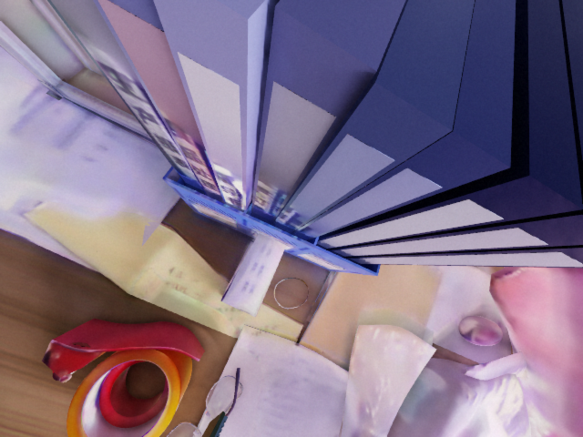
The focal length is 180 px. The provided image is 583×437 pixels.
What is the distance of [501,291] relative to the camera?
1.242 ft

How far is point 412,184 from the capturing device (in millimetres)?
81

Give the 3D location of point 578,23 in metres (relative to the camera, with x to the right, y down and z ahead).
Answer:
(0.179, -0.122, 0.110)

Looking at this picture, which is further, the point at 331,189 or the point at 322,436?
the point at 322,436

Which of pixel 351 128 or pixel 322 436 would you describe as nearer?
pixel 351 128

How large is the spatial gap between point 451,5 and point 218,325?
395mm

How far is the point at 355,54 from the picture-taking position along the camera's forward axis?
0.052 metres

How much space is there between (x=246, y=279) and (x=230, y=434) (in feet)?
0.803

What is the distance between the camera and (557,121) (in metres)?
0.074

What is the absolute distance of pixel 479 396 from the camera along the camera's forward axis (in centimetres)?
31.2

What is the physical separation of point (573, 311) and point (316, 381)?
0.523m

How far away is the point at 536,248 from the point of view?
0.304 feet

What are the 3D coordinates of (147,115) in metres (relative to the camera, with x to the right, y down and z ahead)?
(-0.096, -0.069, 0.117)

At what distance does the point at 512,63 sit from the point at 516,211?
2.50 inches

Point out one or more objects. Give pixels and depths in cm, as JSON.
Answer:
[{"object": "long yellow paper", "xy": [112, 233], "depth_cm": 28.5}, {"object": "crumpled plastic bag", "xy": [390, 348], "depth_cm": 32.6}, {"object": "thin framed glasses", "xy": [227, 384], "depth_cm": 27.7}, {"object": "binder", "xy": [539, 230], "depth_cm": 8.1}]

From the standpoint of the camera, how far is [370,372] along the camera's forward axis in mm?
308

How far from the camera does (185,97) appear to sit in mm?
84

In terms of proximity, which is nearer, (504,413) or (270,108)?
(270,108)
